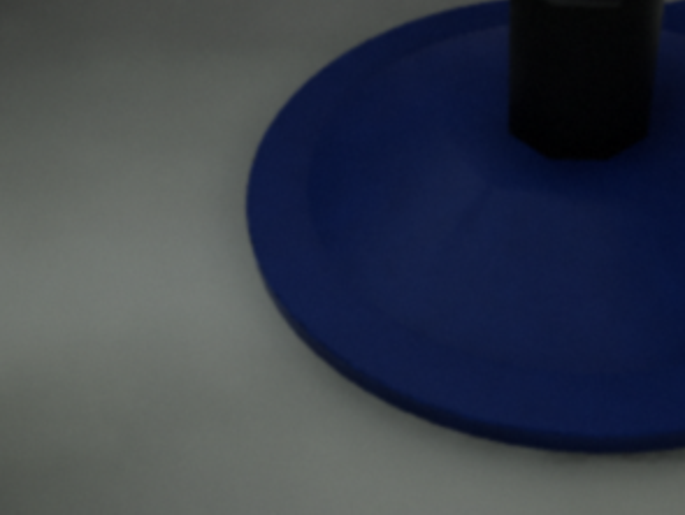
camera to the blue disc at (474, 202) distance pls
The distance from the camera to the blue disc at (474, 202) is 14.2 cm.

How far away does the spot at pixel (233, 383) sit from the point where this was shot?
The camera sees the spot at pixel (233, 383) at a depth of 13.9 cm.

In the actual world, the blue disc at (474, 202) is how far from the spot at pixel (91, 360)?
distance from the blue disc at (474, 202) to the spot at pixel (91, 360) is roughly 5.7 cm

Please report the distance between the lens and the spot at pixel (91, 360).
The spot at pixel (91, 360) has a depth from the camera of 14.5 cm.

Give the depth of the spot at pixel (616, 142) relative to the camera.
In camera coordinates, the spot at pixel (616, 142) has a depth of 14.3 cm.

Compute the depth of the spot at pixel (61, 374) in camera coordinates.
As far as I can tell, the spot at pixel (61, 374) is 14.4 cm from the camera.

